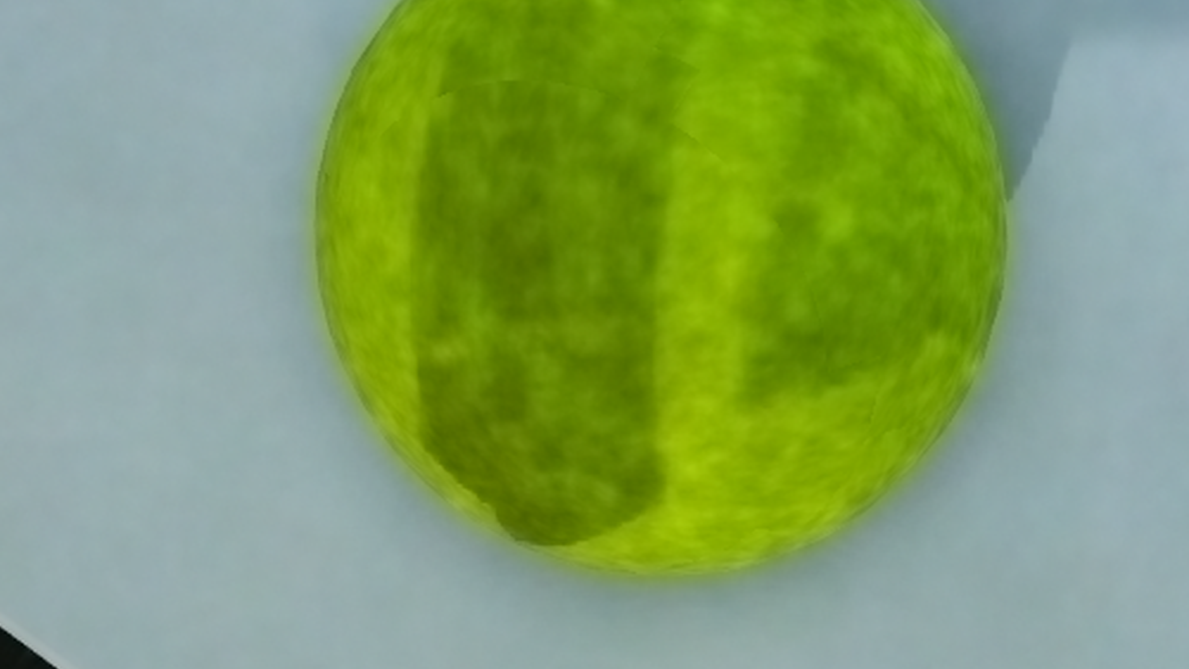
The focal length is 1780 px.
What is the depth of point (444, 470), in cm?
15.5
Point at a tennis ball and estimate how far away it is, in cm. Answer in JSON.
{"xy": [530, 255], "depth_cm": 14.0}
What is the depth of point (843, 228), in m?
0.143
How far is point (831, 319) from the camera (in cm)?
14.4
